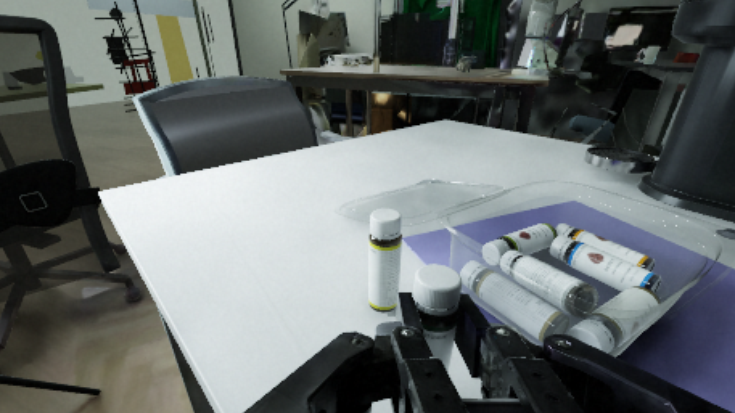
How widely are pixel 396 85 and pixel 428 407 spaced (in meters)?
1.70

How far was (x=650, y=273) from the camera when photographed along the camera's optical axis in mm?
250

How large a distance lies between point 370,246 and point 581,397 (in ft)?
0.48

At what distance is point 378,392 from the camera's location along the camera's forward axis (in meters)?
0.12

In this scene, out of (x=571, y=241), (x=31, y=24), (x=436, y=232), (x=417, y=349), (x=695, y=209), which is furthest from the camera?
(x=31, y=24)

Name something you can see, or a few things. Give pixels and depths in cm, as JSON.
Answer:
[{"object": "white bottle", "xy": [574, 257], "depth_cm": 28.6}, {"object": "round drip tray", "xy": [637, 158], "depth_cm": 51.2}]

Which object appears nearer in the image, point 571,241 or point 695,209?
point 571,241

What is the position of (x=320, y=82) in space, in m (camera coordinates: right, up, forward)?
(-0.242, 0.657, 1.814)

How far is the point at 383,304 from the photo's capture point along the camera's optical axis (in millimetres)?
249

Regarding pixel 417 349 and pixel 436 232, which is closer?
pixel 417 349

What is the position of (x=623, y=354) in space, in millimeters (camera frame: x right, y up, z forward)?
(168, -97, 215)

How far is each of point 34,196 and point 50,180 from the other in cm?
6.7

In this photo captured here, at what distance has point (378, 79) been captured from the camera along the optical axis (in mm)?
1672

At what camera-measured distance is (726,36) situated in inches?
14.08

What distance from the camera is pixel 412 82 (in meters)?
1.61

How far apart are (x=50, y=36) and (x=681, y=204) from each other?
1756 mm

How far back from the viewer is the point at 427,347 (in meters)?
0.11

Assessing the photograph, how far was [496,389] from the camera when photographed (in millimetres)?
108
